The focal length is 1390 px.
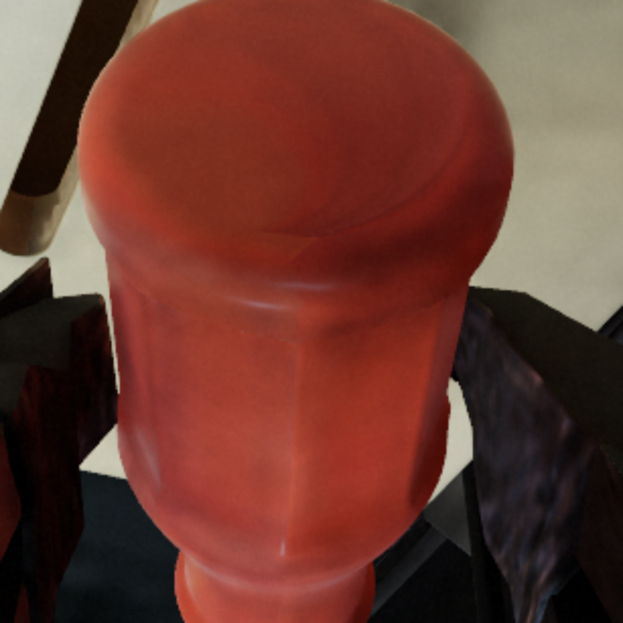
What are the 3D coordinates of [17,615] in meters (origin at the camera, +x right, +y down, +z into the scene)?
(-0.021, 0.022, 0.100)

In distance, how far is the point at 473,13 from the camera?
0.458ft

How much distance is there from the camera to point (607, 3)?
0.456 feet

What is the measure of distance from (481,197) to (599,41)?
61mm

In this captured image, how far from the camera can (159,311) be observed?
9.3cm

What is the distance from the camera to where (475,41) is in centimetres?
14.3

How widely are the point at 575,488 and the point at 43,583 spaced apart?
0.04 metres

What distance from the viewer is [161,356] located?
0.10 m

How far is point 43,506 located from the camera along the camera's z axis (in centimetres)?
10.3

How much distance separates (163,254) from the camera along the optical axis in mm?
86

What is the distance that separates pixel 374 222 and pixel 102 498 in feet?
1.17

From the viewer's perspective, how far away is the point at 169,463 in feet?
0.36

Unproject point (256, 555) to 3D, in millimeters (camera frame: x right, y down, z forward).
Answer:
(-4, 20, 113)

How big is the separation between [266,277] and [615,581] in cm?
2.9

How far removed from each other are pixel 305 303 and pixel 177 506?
0.03 meters

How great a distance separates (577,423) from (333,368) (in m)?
0.02

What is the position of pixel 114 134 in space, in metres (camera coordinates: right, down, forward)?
(-0.013, -0.012, 0.090)

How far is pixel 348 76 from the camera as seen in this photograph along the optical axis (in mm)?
94
